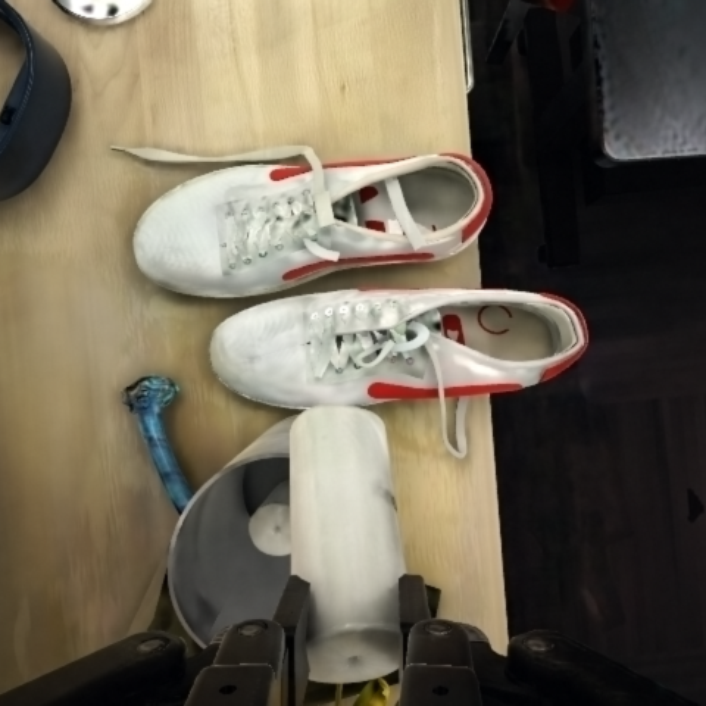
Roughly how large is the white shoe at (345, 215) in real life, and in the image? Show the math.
Actual span ≈ 22.9 cm
Edges: (133, 246), (492, 195)
Span in pixels = √((492 − 133)² + (246 − 195)²) = 363 px
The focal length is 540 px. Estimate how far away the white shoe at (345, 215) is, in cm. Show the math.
Distance from the camera = focal length × actual span ÷ span in pixels = 540 × 22.9 ÷ 363 = 34.1 cm
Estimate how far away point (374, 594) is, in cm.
13.8
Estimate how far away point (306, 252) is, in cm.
32.9
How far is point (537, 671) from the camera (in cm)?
9.5
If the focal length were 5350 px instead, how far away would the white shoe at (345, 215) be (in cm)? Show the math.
Distance from the camera = focal length × actual span ÷ span in pixels = 5350 × 22.9 ÷ 363 = 337.5 cm
